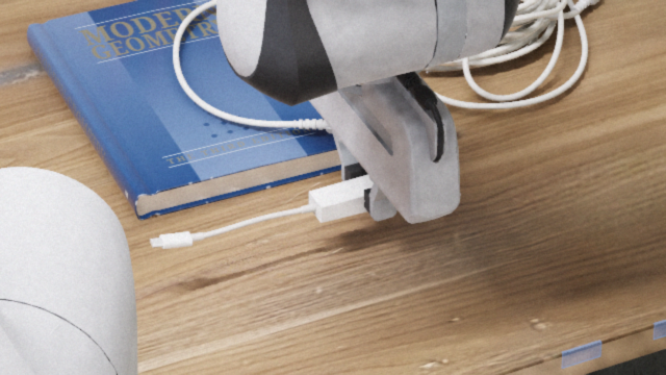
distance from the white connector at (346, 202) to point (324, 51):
0.26 meters
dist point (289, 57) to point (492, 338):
0.30 meters
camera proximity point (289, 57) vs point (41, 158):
Point (289, 57)
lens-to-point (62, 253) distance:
1.17 meters
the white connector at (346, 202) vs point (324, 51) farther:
The white connector at (346, 202)
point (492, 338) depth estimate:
1.75 meters
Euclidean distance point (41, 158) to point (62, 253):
0.75 meters
